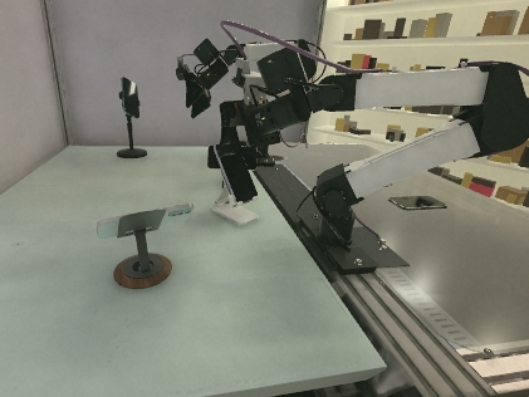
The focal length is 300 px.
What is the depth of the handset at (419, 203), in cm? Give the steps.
Physical size ~ 15.4 cm
Endpoints: (390, 203), (443, 203)
Size in pixels = 443 - 390 = 53 px
Depth = focal length * physical size / size in pixels = 300 * 15.4 / 53 = 87.2 cm
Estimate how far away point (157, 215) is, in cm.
45.5
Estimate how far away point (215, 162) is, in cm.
87.7
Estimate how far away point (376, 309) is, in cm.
44.8
